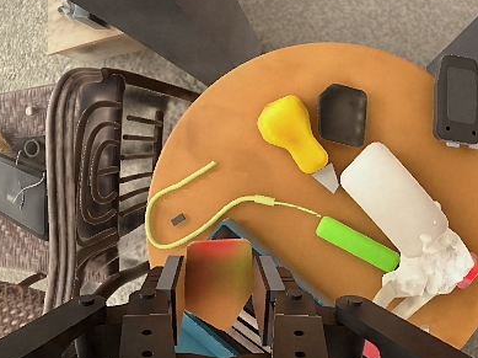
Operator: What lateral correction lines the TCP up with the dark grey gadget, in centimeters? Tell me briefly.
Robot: 17.6 cm to the right or so.
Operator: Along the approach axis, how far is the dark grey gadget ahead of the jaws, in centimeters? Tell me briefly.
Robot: Close to 9.7 cm.
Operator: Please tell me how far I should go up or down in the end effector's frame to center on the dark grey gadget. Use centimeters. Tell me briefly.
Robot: I'd say 8.2 cm up.
